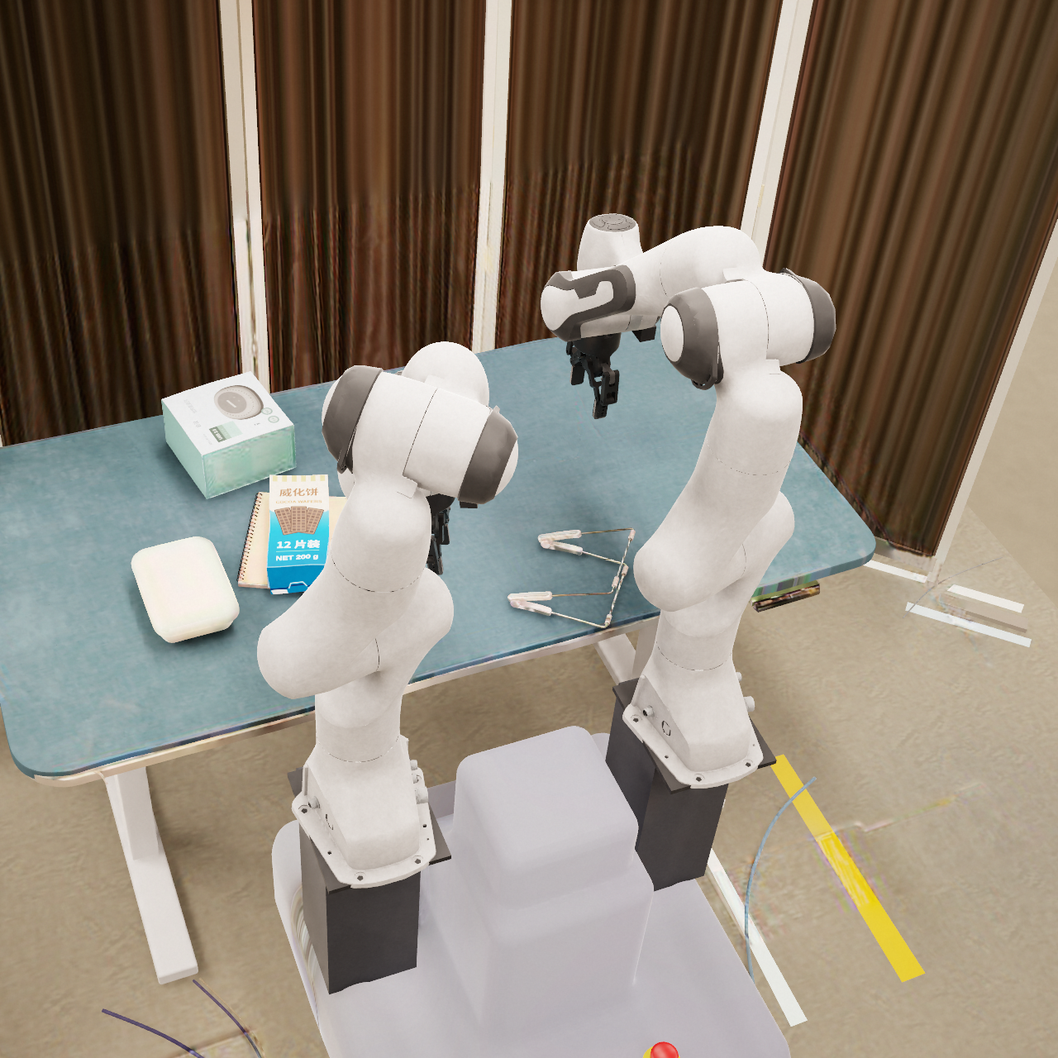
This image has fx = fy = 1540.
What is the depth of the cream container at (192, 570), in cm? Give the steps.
Physical size ≈ 13.0 cm
Edges: (143, 603), (226, 574)
Apparent size = √((226 - 143)² + (603 - 574)²) = 88 px
Depth = focal length · physical size / apparent size = 1540 · 13.0 / 88 = 227.5 cm
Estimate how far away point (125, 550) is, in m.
2.440
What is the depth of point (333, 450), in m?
1.669
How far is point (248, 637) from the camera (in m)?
2.328
